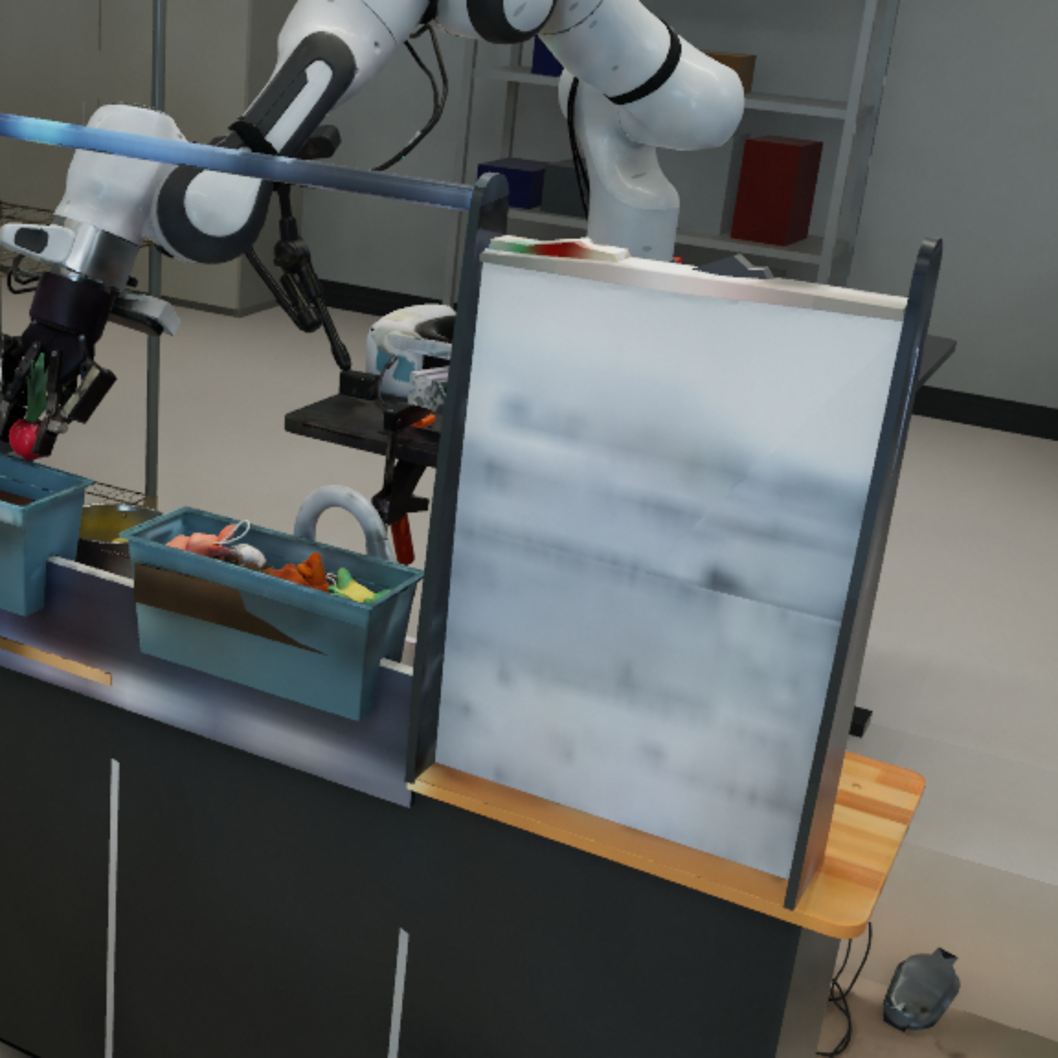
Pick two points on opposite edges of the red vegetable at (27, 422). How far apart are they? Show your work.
True span: about 10.1 cm
Edges: (25, 460), (32, 360)
Apparent span = sqrt((32 - 25)^2 + (460 - 360)^2) = 100 px
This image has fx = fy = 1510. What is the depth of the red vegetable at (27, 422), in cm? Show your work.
Distance from the camera = focal length * true span / apparent span = 1510 * 10.1 / 100 = 152.5 cm
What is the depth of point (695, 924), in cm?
124.0
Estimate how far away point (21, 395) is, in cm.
151.5
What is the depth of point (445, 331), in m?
2.003
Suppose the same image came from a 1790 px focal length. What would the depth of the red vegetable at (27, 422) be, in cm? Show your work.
Distance from the camera = focal length * true span / apparent span = 1790 * 10.1 / 100 = 180.8 cm
